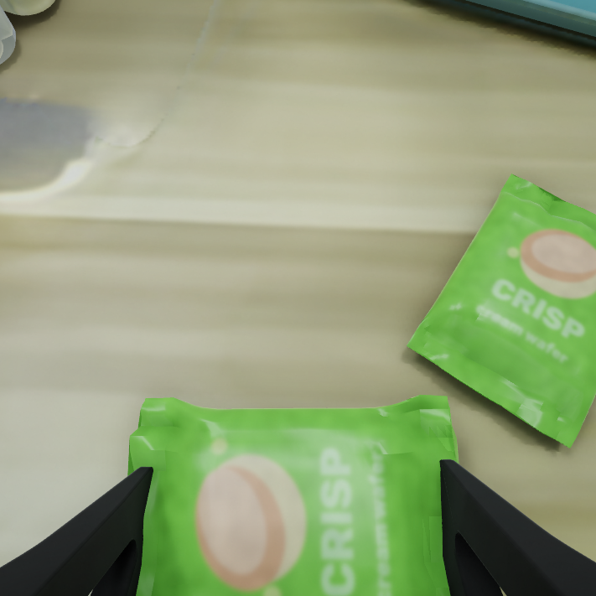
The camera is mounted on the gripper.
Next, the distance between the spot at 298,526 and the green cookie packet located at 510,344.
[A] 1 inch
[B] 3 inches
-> B
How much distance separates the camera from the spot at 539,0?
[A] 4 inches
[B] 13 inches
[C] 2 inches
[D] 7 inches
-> D
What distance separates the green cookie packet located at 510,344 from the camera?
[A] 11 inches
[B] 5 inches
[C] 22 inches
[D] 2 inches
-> B
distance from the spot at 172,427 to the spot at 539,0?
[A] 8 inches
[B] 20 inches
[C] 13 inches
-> A
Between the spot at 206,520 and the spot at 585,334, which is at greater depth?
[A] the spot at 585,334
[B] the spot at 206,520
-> A
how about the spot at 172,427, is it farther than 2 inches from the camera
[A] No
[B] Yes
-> B
